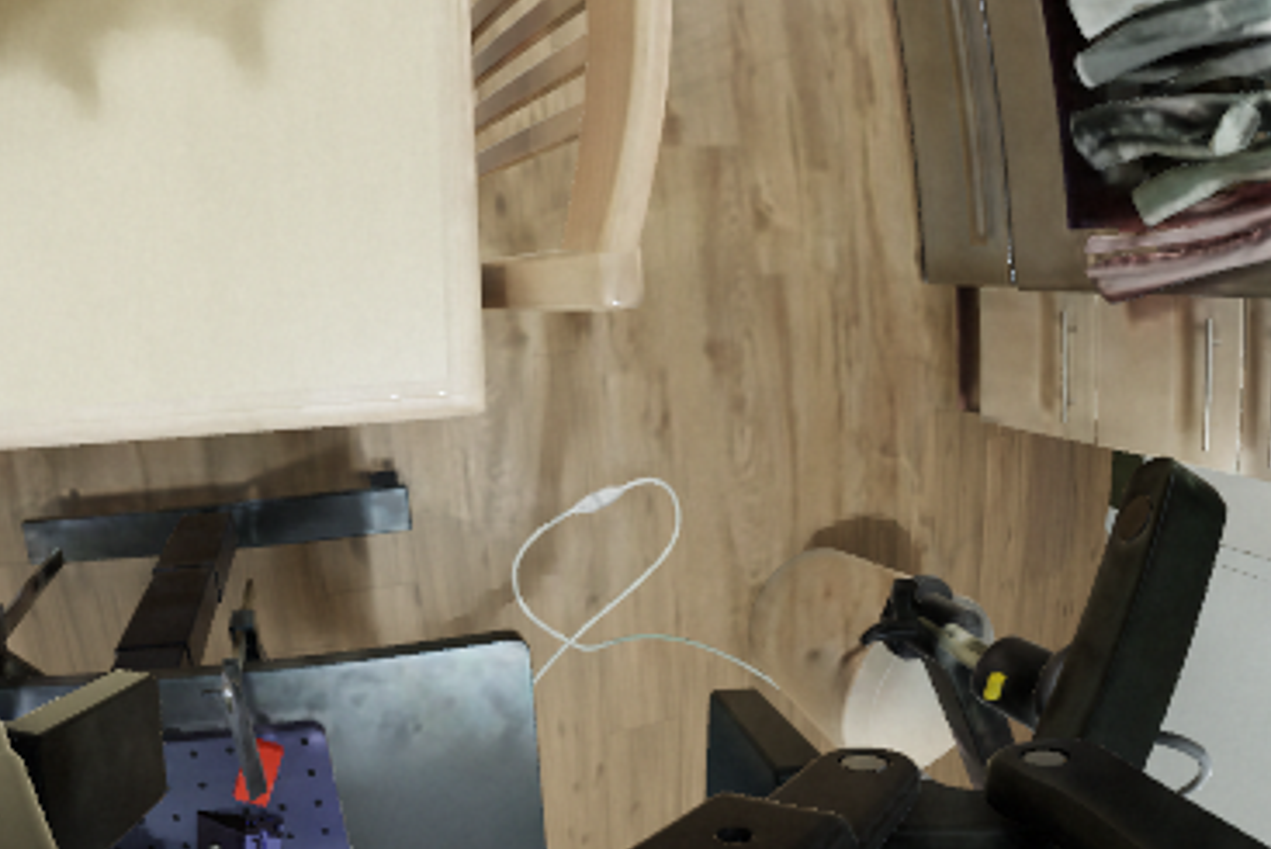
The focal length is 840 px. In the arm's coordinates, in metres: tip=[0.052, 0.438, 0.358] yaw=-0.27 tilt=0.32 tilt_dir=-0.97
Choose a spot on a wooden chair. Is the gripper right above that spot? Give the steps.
Wooden chair: at (597, 244)
Where the gripper would land: (341, 404)
Offset right in the picture ≈ 0.137 m
Offset up in the picture ≈ 0.098 m
Picture right, in the arm's axes = (cos(yaw), sin(yaw)) = (cos(-0.27), sin(-0.27)) = (0.964, -0.267)
Picture up, in the arm's axes = (-sin(yaw), cos(yaw)) = (0.267, 0.964)
Move = offset right × picture right + offset up × picture up = 0.137 × (0.964, -0.267) + 0.098 × (0.267, 0.964) = (0.158, 0.058) m
Goal = tip + move = (0.052, 0.438) + (0.158, 0.058) = (0.210, 0.496) m
Length of the move = √(0.158² + 0.058²) = 0.168 m
Lined up (within 0.02 m)? 0.168 ≥ 0.02, so no
